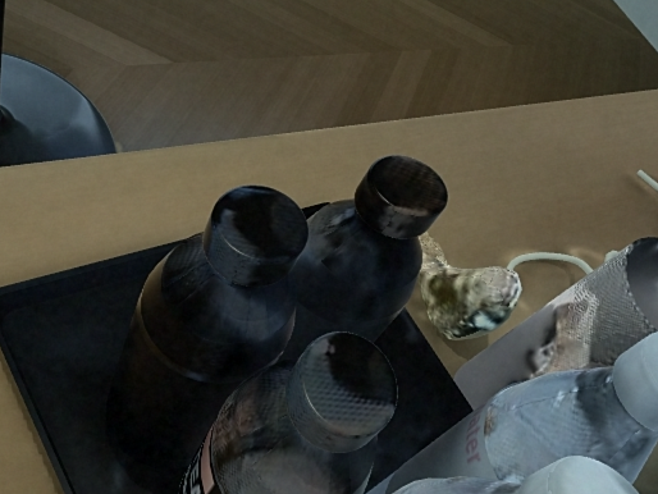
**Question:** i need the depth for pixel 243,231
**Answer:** ~26.9 cm

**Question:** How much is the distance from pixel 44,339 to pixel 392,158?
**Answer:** ~21.6 cm

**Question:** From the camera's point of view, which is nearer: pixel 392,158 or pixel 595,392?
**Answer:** pixel 595,392

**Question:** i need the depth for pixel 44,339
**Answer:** ~39.9 cm

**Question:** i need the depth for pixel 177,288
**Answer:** ~28.9 cm

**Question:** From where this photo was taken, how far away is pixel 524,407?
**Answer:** ~28.5 cm

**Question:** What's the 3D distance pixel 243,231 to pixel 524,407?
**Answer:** ~12.7 cm

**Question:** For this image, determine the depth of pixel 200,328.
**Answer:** ~28.6 cm

